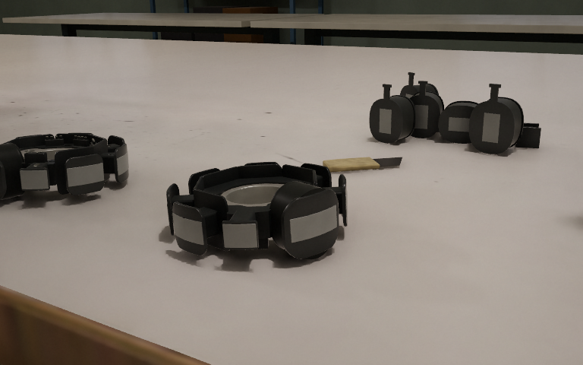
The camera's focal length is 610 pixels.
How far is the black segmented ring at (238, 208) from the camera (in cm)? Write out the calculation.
Physical span ≈ 8.2 cm
Opposite edges: (167, 207), (347, 212)
Apparent span = √((347 − 167)² + (212 − 207)²) = 180 px
Depth = focal length × physical span / apparent span = 610 × 8.2 / 180 = 27.8 cm
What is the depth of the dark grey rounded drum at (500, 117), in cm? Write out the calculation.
Physical span ≈ 4.2 cm
Opposite edges: (479, 151), (512, 99)
Apparent span = √((512 − 479)² + (151 − 99)²) = 62 px
Depth = focal length × physical span / apparent span = 610 × 4.2 / 62 = 41.3 cm
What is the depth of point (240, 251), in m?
0.27
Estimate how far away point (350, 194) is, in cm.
34.4
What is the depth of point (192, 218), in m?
0.25
